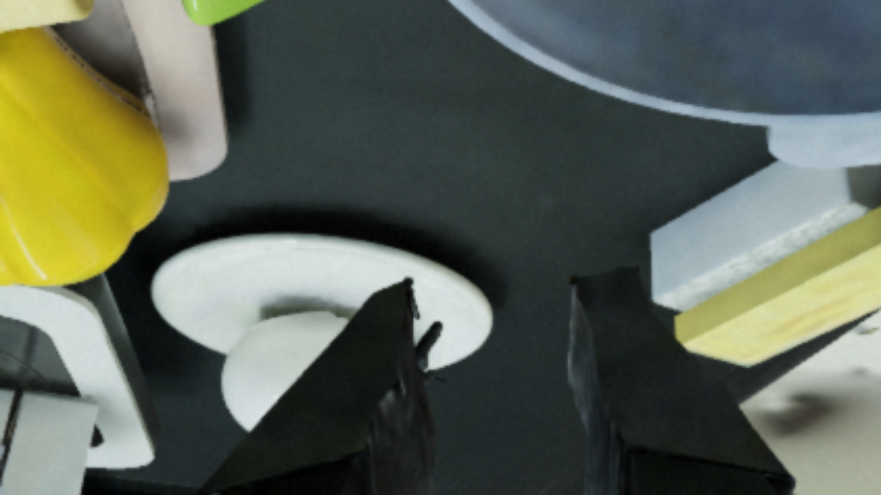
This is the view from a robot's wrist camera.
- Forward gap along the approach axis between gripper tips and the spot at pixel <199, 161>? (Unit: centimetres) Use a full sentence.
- For the fingertips to be even with the spot at pixel <199, 161>, the arm must advance 13cm.
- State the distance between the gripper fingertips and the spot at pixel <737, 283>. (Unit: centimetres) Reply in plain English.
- Straight-line range from the fingertips to the spot at pixel <737, 283>: 19cm.
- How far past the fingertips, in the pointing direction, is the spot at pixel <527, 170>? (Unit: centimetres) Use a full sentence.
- The forward distance from the fingertips along the approach axis to the spot at pixel <527, 170> is 15cm.
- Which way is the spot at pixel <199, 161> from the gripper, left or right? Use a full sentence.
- For alignment with the spot at pixel <199, 161>, the direction of travel is left.
